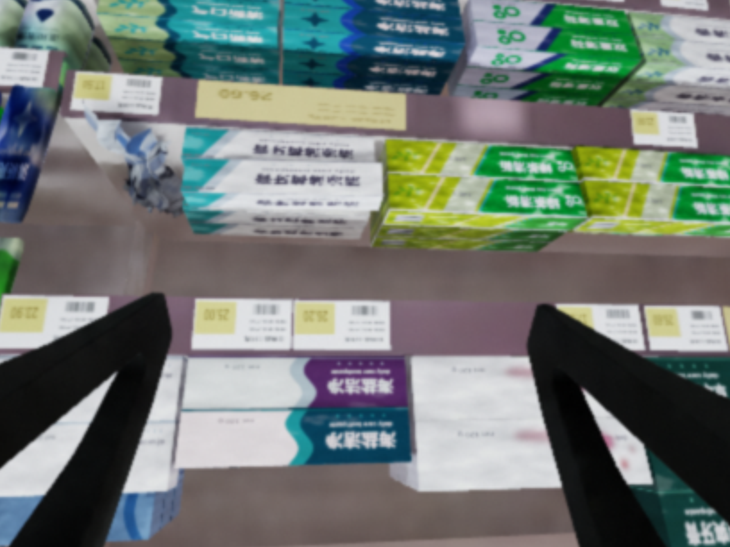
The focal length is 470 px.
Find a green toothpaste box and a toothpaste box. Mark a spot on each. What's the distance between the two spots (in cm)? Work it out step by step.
Green toothpaste box: pixel (636, 199), depth: about 53.1 cm
Toothpaste box: pixel (312, 374), depth: about 41.4 cm
Offset across the image: about 39.1 cm
Depth offset = 53.1 - 41.4 = 11.7 cm
Straight-line distance = sqrt(offset across the image^2 + depth offset^2) = sqrt(39.1^2 + 11.7^2) = 40.8 cm
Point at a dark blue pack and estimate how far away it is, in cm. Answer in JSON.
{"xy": [38, 118], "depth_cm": 47.3}
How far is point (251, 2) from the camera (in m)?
0.588
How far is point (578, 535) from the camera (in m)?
0.092
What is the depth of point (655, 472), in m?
0.416
